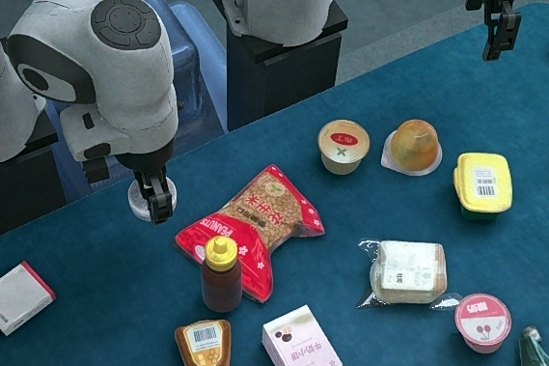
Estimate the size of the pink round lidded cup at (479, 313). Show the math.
Real span ≈ 8.0 cm
Endpoints: (469, 295), (498, 346)
Apparent span = √((498 − 469)² + (346 − 295)²) = 59 px
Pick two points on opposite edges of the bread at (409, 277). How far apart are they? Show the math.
Real span ≈ 8.4 cm
Endpoints: (409, 303), (410, 242)
Apparent span = √((410 − 409)² + (303 − 242)²) = 61 px
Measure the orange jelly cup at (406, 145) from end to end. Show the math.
Real span ≈ 8.7 cm
Endpoints: (385, 140), (441, 154)
Apparent span = √((441 − 385)² + (154 − 140)²) = 58 px
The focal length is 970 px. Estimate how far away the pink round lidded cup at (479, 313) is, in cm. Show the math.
Distance = focal length × real span ÷ apparent span = 970 × 8.0 ÷ 59 = 131.5 cm
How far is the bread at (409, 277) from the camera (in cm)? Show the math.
Distance = focal length × real span ÷ apparent span = 970 × 8.4 ÷ 61 = 133.6 cm
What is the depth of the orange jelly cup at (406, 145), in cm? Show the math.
Distance = focal length × real span ÷ apparent span = 970 × 8.7 ÷ 58 = 145.5 cm
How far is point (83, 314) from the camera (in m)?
1.307
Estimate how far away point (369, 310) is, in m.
1.339
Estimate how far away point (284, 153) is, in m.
1.459
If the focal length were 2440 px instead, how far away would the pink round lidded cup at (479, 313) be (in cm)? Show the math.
Distance = focal length × real span ÷ apparent span = 2440 × 8.0 ÷ 59 = 330.8 cm
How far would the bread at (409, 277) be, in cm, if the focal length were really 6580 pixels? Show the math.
Distance = focal length × real span ÷ apparent span = 6580 × 8.4 ÷ 61 = 906.1 cm
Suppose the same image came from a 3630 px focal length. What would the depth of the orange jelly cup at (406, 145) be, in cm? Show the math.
Distance = focal length × real span ÷ apparent span = 3630 × 8.7 ÷ 58 = 544.5 cm
